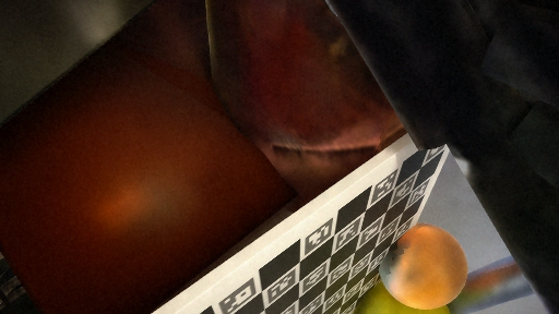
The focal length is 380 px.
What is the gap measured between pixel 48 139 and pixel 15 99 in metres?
0.064

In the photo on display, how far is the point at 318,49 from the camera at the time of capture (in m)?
0.162

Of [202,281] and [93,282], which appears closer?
[202,281]

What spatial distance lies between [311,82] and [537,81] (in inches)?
3.41

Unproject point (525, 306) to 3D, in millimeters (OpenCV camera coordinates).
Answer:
(254, 155, 394)

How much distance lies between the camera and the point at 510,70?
0.351 feet

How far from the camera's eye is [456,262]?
24.4 cm

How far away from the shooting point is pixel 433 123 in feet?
0.424

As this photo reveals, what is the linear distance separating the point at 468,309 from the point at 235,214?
0.633 feet

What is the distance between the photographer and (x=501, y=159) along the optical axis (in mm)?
120

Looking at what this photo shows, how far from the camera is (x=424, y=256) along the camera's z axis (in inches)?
9.58

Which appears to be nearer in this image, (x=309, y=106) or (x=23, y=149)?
(x=309, y=106)

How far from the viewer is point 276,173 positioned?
0.223 m

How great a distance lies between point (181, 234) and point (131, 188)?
0.120 feet

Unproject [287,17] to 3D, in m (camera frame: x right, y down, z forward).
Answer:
(0.004, -0.060, 0.164)

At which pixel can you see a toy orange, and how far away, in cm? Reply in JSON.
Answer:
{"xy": [433, 267], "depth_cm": 24.0}

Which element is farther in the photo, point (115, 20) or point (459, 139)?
point (115, 20)

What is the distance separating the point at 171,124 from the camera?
8.83 inches
